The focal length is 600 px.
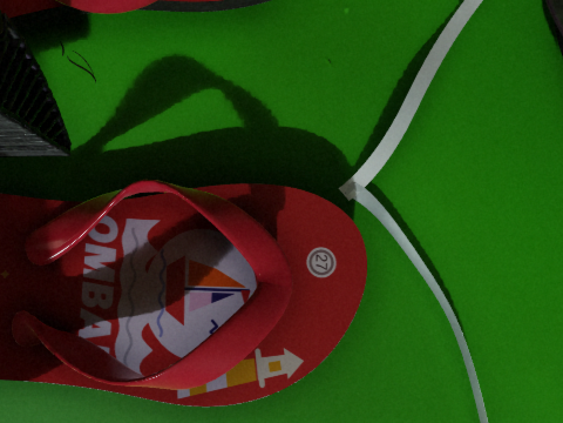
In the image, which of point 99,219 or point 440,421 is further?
point 440,421

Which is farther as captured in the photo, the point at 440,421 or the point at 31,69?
the point at 440,421

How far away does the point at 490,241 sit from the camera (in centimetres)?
26.2

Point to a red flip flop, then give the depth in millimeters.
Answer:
(130, 297), 201 millimeters

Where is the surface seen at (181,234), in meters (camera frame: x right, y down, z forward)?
(-0.035, 0.008, 0.208)

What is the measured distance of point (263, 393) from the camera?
205 millimetres

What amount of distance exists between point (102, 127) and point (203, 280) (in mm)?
71

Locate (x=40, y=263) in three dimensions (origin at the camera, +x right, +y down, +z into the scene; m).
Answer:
(-0.079, 0.017, 0.193)

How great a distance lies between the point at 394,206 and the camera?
0.252m

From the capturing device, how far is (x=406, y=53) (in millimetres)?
264

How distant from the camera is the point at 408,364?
0.799ft

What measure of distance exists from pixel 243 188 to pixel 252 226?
0.027m

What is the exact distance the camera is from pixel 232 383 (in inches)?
8.01

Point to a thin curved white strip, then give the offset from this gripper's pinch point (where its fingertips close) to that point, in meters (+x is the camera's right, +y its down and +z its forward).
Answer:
(426, 75), offset (0.137, -0.086, 0.068)

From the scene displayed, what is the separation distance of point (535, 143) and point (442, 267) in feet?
0.246

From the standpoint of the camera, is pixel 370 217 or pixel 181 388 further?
pixel 370 217

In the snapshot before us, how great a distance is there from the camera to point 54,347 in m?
0.179

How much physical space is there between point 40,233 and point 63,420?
0.067 m

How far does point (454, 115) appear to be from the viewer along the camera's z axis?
0.266 meters
